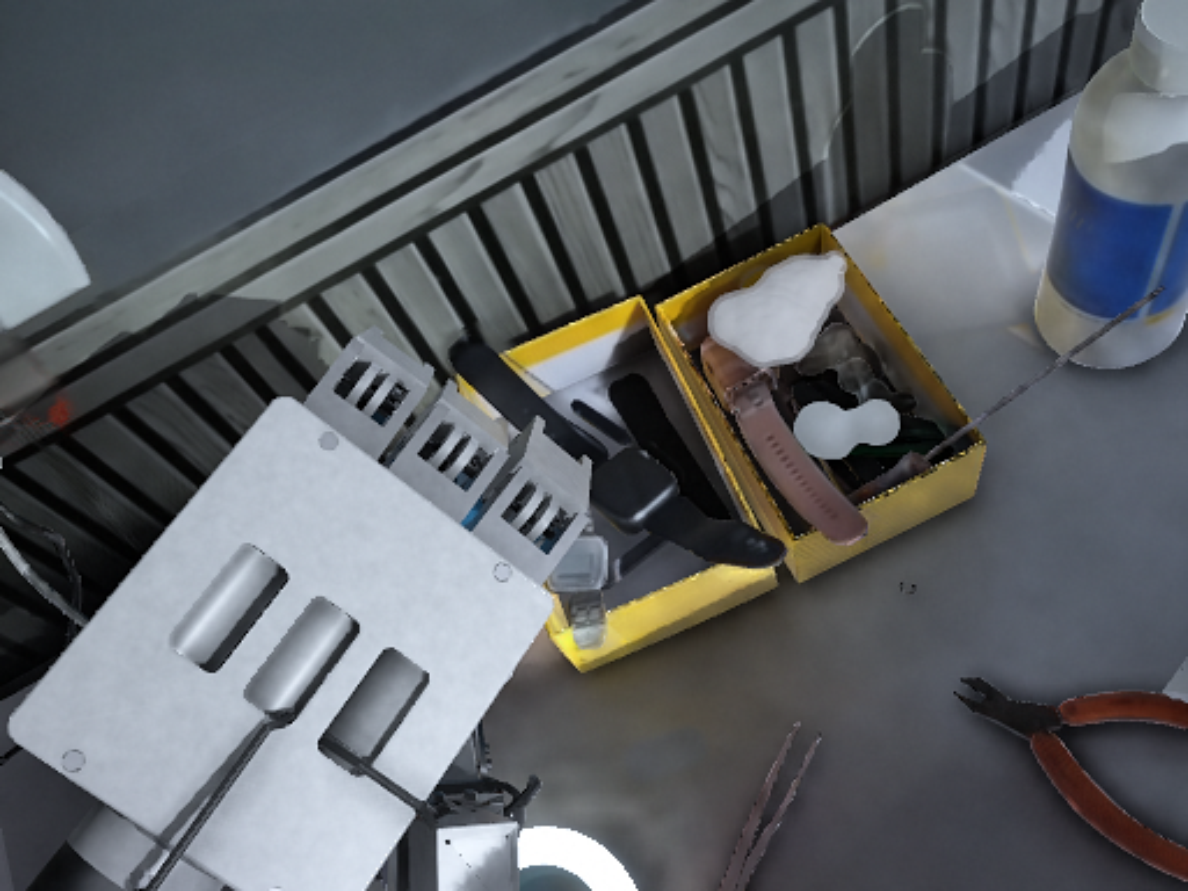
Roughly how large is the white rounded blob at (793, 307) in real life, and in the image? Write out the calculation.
Physical size ≈ 6.7 cm
Opposite edges: (726, 347), (844, 278)
Apparent size = √((844 - 726)² + (347 - 278)²) = 137 px
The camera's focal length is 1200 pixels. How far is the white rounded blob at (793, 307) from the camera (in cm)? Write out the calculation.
Distance = focal length · physical size / apparent size = 1200 · 6.7 / 137 = 58.7 cm
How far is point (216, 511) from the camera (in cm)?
32.5
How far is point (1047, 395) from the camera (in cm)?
57.3
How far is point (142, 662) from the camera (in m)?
0.312
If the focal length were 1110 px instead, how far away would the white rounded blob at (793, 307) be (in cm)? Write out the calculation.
Distance = focal length · physical size / apparent size = 1110 · 6.7 / 137 = 54.3 cm
